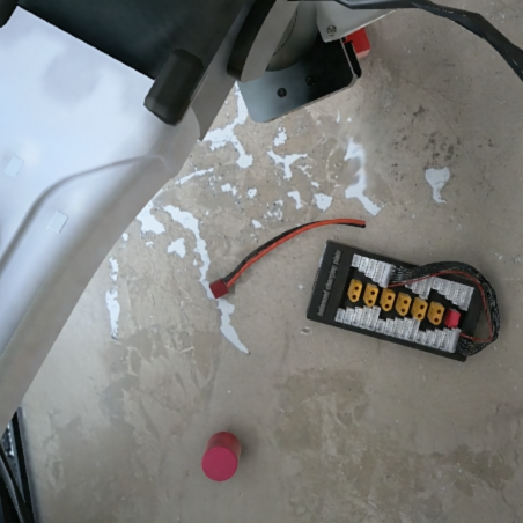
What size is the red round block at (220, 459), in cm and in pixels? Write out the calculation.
Real span: about 4.0 cm
Edges: (215, 481), (227, 431)
Apparent span = sqrt((227 - 215)^2 + (481 - 431)^2) = 51 px
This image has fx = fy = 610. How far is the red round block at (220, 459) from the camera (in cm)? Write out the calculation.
Depth = focal length * real span / apparent span = 610 * 4.0 / 51 = 47.8 cm
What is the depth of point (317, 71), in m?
0.344
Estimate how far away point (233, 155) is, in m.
0.507
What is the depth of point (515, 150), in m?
0.511
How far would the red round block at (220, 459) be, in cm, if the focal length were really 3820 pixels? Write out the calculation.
Depth = focal length * real span / apparent span = 3820 * 4.0 / 51 = 299.6 cm
